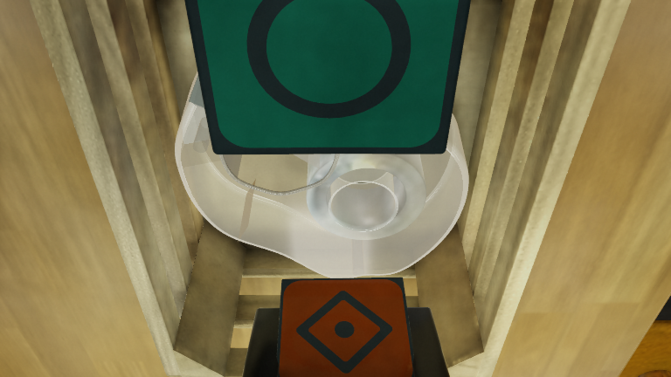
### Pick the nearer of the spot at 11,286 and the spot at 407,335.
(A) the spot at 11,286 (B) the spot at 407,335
B

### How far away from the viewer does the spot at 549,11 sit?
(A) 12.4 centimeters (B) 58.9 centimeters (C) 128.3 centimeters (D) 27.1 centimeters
A

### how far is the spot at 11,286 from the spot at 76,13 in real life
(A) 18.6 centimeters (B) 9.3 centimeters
A

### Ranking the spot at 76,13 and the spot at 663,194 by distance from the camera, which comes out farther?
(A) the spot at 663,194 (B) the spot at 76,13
A

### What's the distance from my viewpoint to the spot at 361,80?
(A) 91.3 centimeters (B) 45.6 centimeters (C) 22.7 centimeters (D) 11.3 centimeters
D

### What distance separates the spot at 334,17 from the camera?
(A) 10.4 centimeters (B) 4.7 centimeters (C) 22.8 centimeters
A

